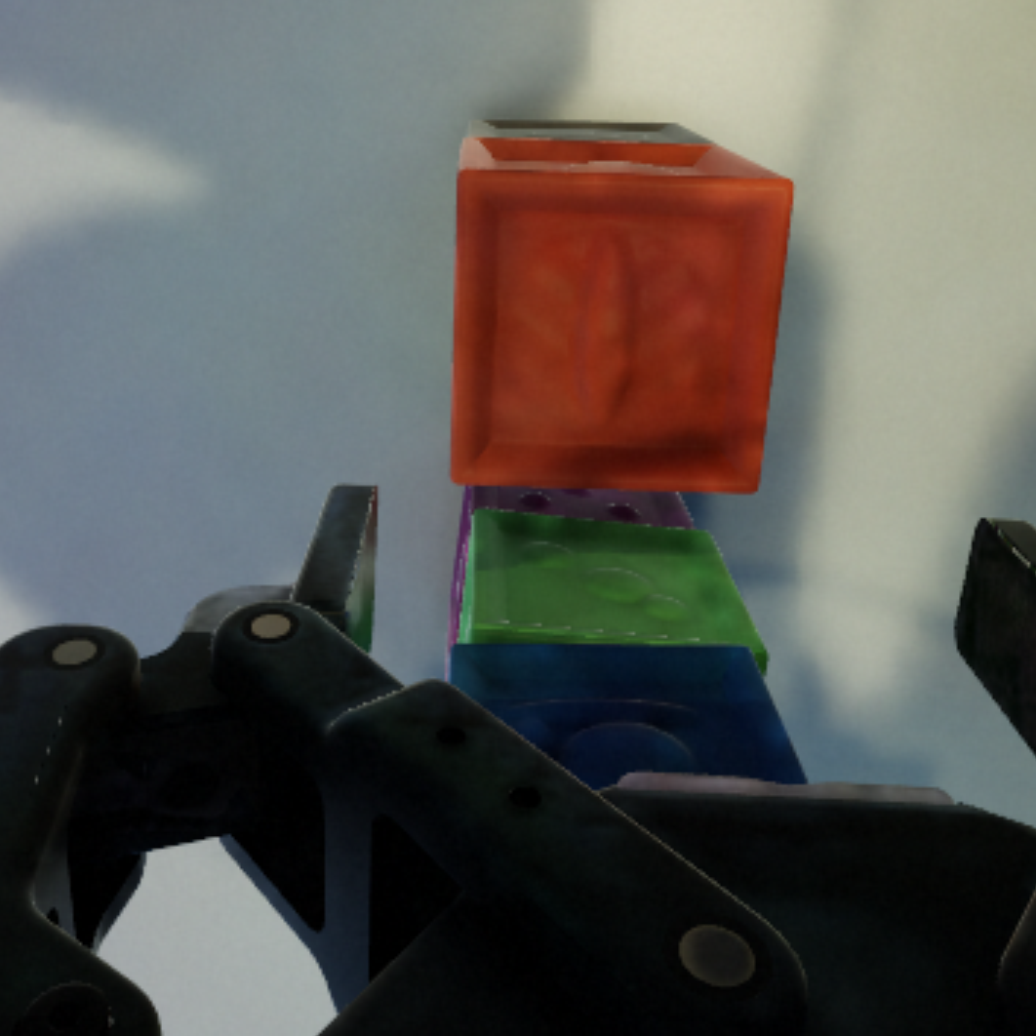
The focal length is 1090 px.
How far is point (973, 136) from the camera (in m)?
0.273
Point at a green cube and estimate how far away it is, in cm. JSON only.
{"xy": [507, 577], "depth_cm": 21.8}
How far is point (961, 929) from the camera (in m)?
0.081
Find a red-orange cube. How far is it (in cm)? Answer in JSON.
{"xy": [577, 264], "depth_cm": 17.7}
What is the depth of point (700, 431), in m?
0.186
